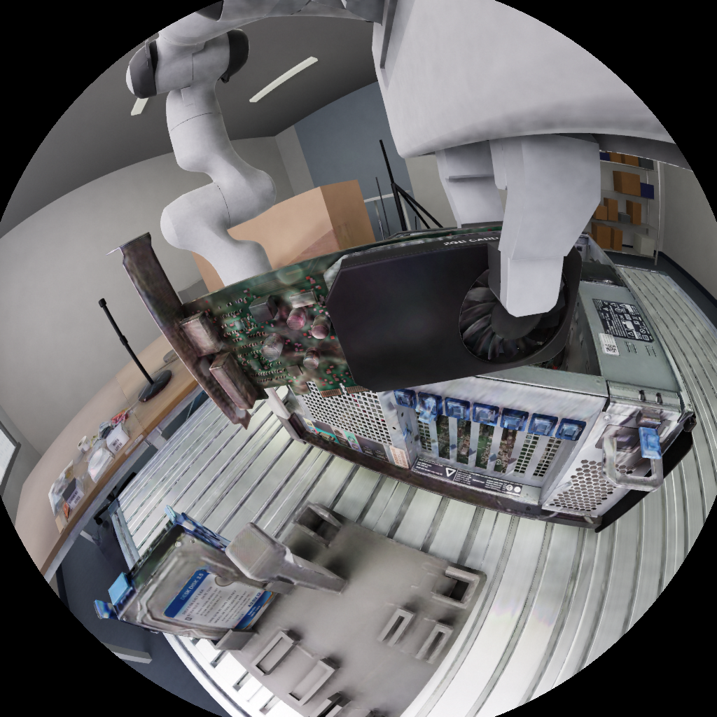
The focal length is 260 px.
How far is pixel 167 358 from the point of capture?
1.051 m

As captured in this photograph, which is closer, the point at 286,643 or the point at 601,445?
the point at 601,445

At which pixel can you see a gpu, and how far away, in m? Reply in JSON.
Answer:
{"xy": [264, 337], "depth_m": 0.106}

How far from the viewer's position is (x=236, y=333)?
0.105 metres

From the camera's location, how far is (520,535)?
0.606 feet

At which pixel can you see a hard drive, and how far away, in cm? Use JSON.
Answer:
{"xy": [181, 572], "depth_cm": 10.8}

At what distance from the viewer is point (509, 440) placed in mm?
242

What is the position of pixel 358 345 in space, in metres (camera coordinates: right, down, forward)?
(0.000, -0.004, 0.090)

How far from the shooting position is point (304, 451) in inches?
14.05

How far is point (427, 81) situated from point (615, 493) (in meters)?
0.277

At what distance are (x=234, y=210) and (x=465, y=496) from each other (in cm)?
57.5

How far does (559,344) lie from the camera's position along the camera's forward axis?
0.086 m

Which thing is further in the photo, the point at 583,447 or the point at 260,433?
the point at 260,433

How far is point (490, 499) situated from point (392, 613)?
5.67 inches

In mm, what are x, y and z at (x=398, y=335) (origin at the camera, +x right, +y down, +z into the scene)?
(13, -8, 87)

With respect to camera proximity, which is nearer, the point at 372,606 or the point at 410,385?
the point at 410,385

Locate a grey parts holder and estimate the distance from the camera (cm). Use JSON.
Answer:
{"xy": [358, 617], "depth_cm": 15.8}

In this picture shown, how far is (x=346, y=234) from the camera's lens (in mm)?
1279

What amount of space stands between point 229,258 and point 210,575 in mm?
492

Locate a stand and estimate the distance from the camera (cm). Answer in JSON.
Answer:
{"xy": [154, 386], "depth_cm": 84.1}

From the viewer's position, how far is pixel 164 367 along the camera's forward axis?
1.024m
